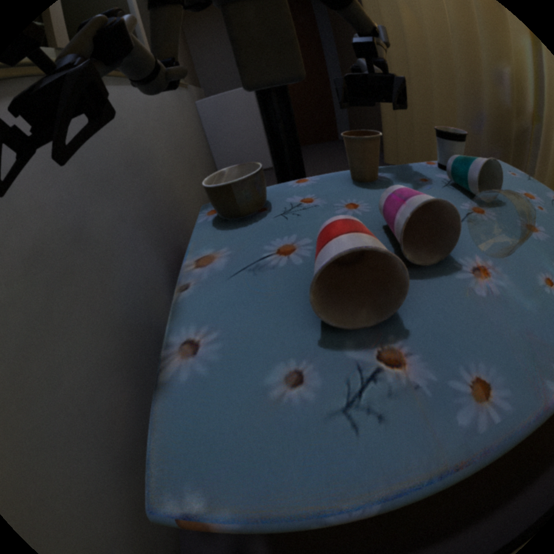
For this image, determine the depth of the brown paper cup at pixel (369, 161). Use a full sentence.
Answer: The brown paper cup at pixel (369, 161) appears at a camera distance of 38.2 centimetres.
Please tell me the depth of the clear tumbler at pixel (499, 228) as seen from the camera. Use a full sentence.
Answer: Relative to the camera, the clear tumbler at pixel (499, 228) sits at a depth of 24.0 centimetres.
How far apart are the clear tumbler at pixel (499, 228) and the brown paper cup at pixel (369, 161) in real space, point to point? Use a full sentence.
Answer: distance from the clear tumbler at pixel (499, 228) to the brown paper cup at pixel (369, 161) is roughly 24.3 centimetres
